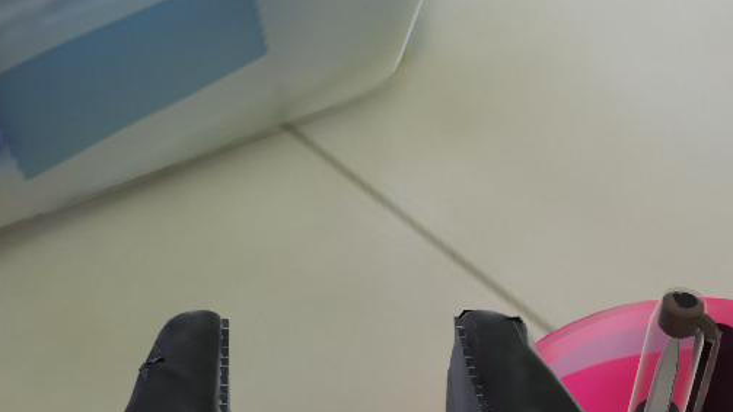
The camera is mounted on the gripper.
Measured from the camera, the clear pen at (665, 364) is 0.253 m away.
The spot at (593, 402) and the clear pen at (665, 364) sit about 0.031 m from each other.
As the crow flies, the spot at (245, 92) to the spot at (222, 373) is 0.313 m.
The spot at (222, 373) is at a depth of 0.094 m.
Ranking the spot at (593, 402) and the spot at (118, 8) by depth, the farther comes out as the spot at (118, 8).
The actual distance between the spot at (13, 70) and the spot at (118, 8) is close to 0.031 m.
